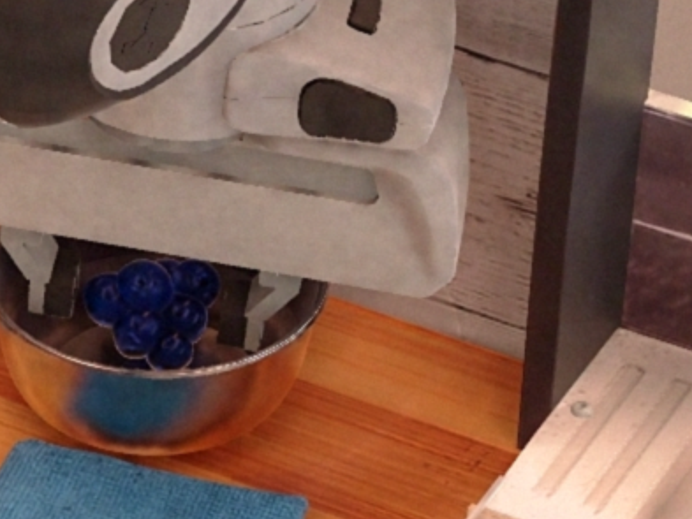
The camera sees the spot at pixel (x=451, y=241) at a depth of 1.39 m.
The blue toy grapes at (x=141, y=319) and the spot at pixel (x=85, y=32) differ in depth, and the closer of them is the spot at pixel (x=85, y=32).
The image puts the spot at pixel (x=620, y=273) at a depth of 1.44 m.
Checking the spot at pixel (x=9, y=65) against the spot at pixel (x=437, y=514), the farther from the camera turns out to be the spot at pixel (x=437, y=514).
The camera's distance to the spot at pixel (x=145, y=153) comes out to 1.38 m.
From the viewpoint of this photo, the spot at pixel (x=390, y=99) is 1.33 m away.
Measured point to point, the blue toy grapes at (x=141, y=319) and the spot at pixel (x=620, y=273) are 0.16 m apart.
